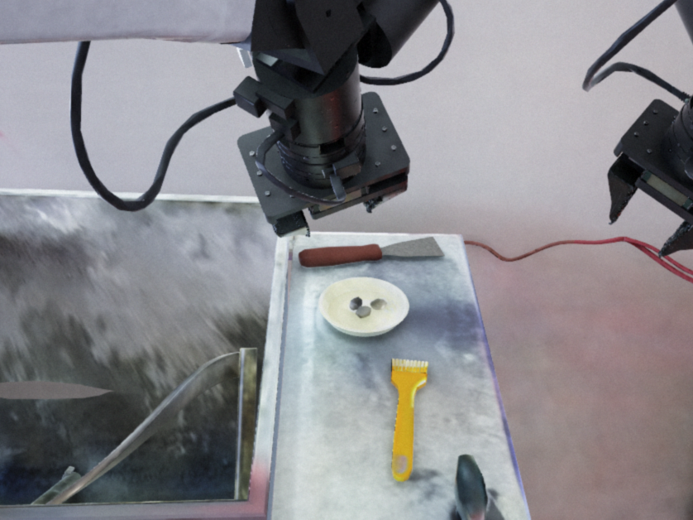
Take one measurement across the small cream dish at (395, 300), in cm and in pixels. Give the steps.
True size ≈ 8.3 cm
Opposite edges: (319, 307), (409, 307)
Size in the image = 409 - 319 = 90 px
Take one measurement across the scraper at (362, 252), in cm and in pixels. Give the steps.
True size ≈ 15.3 cm
Opposite edges: (298, 259), (438, 246)
Size in the image = √((438 - 298)² + (259 - 246)²) = 141 px
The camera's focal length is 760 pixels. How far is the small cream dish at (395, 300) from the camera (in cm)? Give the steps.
Distance from the camera = focal length · true size / size in the image = 760 · 8.3 / 90 = 70.1 cm
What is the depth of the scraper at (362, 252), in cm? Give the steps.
Distance from the camera = focal length · true size / size in the image = 760 · 15.3 / 141 = 82.5 cm
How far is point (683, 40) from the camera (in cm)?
83.4
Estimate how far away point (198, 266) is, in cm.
79.5
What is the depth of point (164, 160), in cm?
49.0
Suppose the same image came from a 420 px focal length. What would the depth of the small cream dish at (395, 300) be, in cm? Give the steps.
Distance from the camera = focal length · true size / size in the image = 420 · 8.3 / 90 = 38.7 cm
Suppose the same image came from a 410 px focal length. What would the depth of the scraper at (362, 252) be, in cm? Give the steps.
Distance from the camera = focal length · true size / size in the image = 410 · 15.3 / 141 = 44.5 cm
